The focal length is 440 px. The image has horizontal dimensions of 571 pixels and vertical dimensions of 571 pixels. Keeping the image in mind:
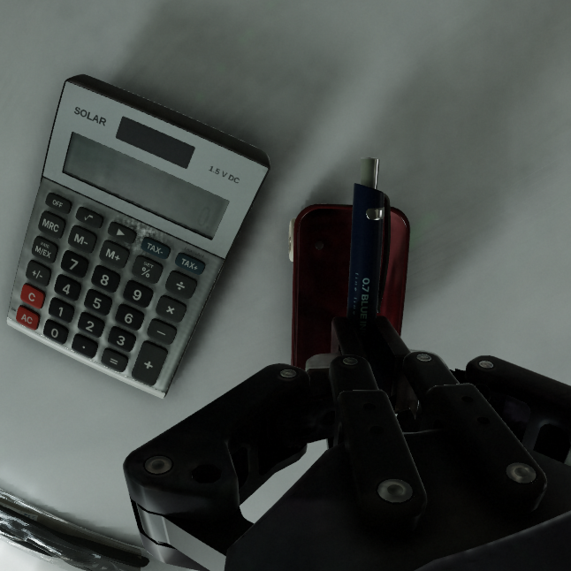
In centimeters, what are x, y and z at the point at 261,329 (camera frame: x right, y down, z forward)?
(-1.3, 2.4, 23.7)

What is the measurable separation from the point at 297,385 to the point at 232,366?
135 millimetres

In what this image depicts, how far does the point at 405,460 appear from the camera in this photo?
0.251ft

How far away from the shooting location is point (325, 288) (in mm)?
204

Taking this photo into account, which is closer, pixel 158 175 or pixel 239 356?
pixel 158 175

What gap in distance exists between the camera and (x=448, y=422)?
3.62 inches

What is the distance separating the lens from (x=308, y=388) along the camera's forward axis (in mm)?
118

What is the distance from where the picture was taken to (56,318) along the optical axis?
0.213 meters

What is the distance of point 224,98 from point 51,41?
0.329 ft

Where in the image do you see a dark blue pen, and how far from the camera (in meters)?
(369,233), 0.150 meters

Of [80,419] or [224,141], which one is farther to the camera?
[80,419]

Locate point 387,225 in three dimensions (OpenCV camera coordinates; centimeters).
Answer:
(3.7, -2.1, 15.5)

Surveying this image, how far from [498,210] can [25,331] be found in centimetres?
27.2

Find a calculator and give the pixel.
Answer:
[153,215]

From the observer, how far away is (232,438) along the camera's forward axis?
96mm

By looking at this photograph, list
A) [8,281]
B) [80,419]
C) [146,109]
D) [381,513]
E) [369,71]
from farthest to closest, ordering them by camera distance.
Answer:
1. [80,419]
2. [8,281]
3. [369,71]
4. [146,109]
5. [381,513]

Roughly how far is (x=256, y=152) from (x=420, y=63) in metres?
0.100

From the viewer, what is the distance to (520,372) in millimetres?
114

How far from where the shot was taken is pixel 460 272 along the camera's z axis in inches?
9.19
